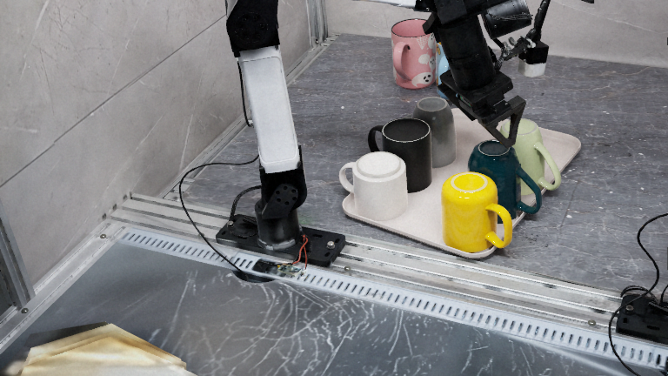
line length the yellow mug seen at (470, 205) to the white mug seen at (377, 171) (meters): 0.2
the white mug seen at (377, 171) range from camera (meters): 1.3
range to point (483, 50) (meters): 1.2
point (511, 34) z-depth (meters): 1.8
